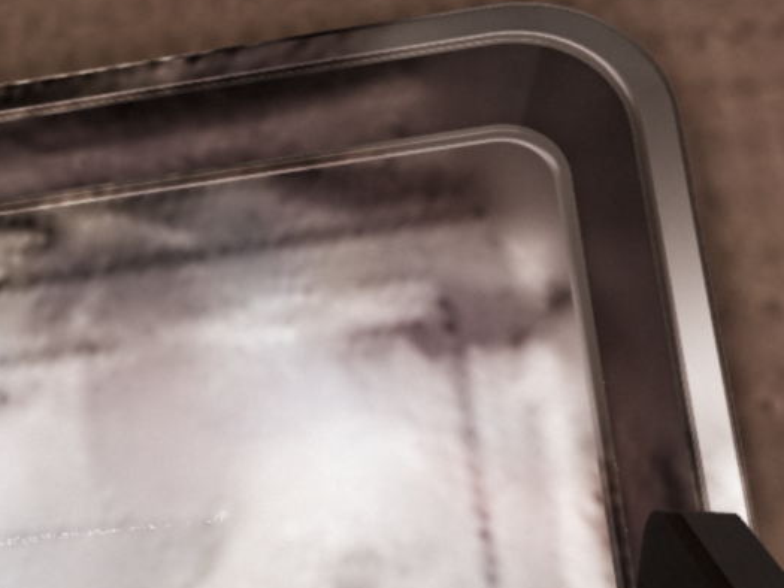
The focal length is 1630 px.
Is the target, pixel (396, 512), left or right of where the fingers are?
Right
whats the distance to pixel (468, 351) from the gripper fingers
Approx. 168 mm
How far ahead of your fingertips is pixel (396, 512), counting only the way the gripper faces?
Approx. 141 mm
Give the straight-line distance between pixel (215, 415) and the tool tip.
Approx. 165 mm
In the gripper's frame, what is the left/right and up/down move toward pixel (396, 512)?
Right by 41 mm, down by 58 mm
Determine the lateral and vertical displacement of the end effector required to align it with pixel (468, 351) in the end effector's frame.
Right by 56 mm, down by 31 mm
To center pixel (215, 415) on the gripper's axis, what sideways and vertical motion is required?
Right by 8 mm, down by 45 mm
